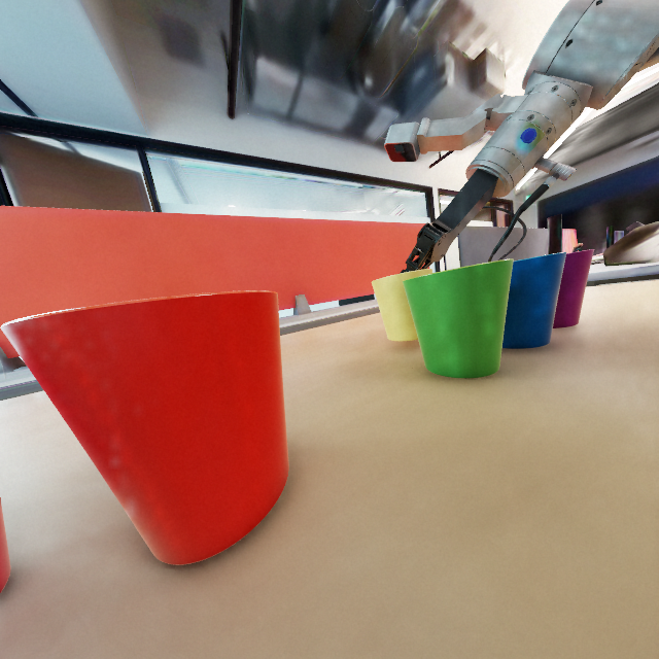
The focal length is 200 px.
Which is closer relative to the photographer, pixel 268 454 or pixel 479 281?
pixel 268 454

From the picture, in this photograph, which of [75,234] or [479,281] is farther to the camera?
[75,234]

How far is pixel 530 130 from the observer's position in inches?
7.64

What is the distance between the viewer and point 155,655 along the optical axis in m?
0.047

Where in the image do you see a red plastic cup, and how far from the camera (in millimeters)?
[208,419], 56 millimeters

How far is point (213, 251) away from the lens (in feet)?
1.876

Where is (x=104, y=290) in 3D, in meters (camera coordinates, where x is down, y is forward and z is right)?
(-0.091, 0.470, -0.529)

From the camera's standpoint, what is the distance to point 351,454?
0.319 feet

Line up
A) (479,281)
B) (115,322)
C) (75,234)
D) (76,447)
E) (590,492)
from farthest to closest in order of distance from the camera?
(75,234) > (76,447) > (479,281) > (590,492) > (115,322)

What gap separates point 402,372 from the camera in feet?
0.604

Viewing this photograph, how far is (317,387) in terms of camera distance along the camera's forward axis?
18.2cm

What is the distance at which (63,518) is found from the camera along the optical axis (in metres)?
0.089

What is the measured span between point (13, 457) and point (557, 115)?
0.544 meters

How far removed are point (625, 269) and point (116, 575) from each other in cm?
118.2

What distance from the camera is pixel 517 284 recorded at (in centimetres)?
17.4

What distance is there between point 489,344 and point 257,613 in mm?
170

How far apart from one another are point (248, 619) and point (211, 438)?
0.044 metres

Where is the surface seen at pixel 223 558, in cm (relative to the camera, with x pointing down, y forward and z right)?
(7.3, 6.4, -3.4)

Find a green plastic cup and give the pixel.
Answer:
(465, 331)
